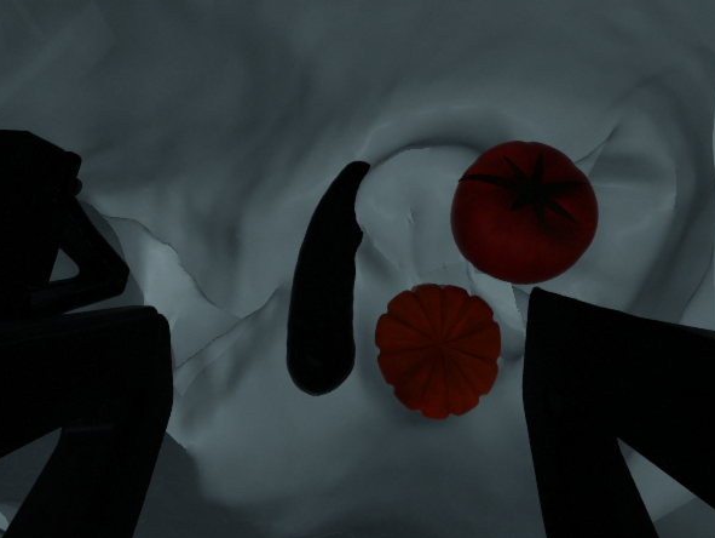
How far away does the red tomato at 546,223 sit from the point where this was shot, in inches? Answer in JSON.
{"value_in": 11.7}

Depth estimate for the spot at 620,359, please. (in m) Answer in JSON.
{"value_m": 0.051}

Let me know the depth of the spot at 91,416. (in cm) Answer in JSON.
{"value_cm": 7.2}

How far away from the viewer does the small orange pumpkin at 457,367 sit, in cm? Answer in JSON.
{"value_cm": 30.2}

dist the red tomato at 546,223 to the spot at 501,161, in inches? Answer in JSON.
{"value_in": 1.6}

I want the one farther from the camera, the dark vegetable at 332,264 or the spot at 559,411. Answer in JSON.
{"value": "dark vegetable at 332,264"}

